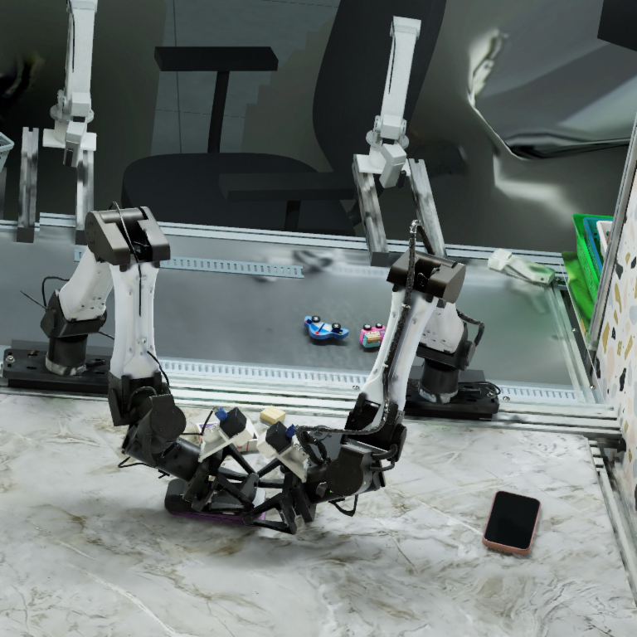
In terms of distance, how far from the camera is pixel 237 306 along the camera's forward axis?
14.074 ft

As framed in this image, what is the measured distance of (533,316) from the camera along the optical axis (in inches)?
173.06

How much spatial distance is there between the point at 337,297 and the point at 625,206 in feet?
1.757

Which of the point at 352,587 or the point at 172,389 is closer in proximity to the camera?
the point at 352,587

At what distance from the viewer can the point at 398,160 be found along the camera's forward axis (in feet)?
14.912

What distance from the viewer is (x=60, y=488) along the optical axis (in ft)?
12.299

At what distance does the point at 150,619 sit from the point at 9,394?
601mm

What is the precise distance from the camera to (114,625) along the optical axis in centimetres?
348.2

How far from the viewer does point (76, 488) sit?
3754 millimetres

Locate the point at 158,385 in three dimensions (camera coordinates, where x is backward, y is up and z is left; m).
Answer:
(-3.710, -0.100, 0.239)

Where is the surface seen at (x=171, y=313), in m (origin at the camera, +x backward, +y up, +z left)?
(-4.239, 0.008, 0.252)

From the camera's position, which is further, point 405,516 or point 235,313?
point 235,313

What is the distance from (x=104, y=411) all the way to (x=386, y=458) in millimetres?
531

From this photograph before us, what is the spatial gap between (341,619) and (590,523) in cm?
50.4

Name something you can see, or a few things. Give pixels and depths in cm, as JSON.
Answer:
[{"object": "pink toy car", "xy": [376, 335], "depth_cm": 421.2}, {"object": "blue toy car", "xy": [323, 333], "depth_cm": 420.8}, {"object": "pink phone case", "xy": [518, 552], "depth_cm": 375.2}]

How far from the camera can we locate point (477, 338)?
4.077 meters

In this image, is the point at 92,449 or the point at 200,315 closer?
the point at 92,449

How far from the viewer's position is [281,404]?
403.7 centimetres
